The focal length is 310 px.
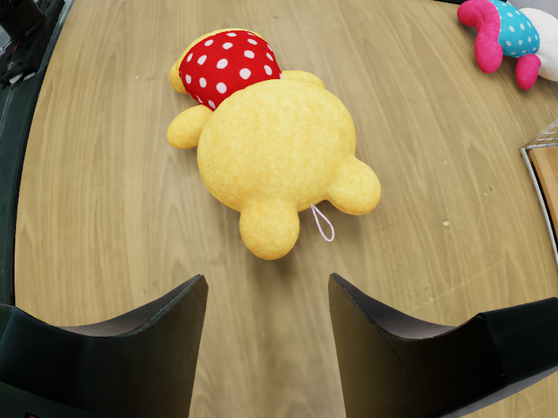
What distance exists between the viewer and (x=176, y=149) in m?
0.254

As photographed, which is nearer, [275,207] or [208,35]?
[275,207]

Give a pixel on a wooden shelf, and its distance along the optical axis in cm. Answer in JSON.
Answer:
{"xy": [546, 156], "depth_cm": 23.2}

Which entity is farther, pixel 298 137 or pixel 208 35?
pixel 208 35

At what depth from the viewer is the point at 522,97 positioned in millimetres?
277

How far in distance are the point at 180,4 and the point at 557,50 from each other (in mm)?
473

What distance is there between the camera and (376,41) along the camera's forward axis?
0.293m

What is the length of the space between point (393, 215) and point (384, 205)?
0.036ft

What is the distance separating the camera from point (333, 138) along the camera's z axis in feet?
0.578

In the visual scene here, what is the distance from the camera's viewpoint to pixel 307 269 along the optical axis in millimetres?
225

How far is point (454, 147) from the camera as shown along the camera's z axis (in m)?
0.255

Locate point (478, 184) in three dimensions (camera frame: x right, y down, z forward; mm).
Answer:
(185, -23, 244)

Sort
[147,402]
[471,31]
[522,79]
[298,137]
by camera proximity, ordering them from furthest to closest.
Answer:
[471,31]
[522,79]
[298,137]
[147,402]

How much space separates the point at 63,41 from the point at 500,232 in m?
0.572

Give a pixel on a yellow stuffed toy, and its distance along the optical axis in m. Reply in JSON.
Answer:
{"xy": [275, 171], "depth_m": 0.169}

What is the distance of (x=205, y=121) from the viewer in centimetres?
21.4

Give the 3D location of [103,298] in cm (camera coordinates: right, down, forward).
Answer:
(-14.5, 7.3, 21.7)

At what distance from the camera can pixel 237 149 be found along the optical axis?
168 millimetres

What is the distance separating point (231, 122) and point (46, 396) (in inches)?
6.27
